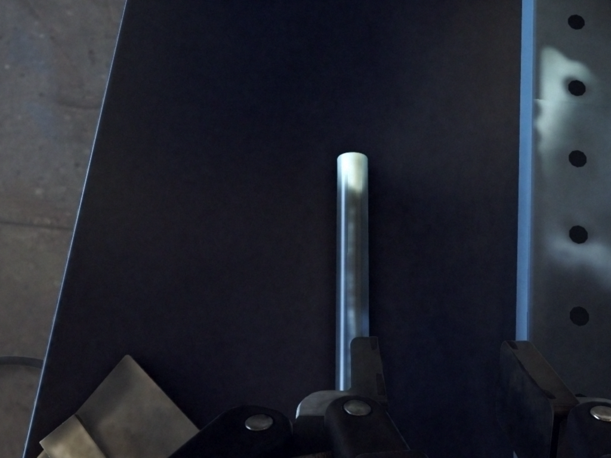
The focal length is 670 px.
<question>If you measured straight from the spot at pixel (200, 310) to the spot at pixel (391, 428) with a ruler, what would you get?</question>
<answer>about 105 millimeters</answer>
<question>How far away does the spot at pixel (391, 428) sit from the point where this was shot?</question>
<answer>about 118 millimeters</answer>
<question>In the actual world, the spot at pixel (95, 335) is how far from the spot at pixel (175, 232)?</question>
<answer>about 41 millimeters</answer>
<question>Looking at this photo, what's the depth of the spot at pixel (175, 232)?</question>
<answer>about 218 millimeters</answer>
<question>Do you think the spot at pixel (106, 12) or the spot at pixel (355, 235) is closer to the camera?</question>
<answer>the spot at pixel (355, 235)</answer>
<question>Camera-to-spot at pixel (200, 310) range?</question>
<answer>about 211 millimeters</answer>
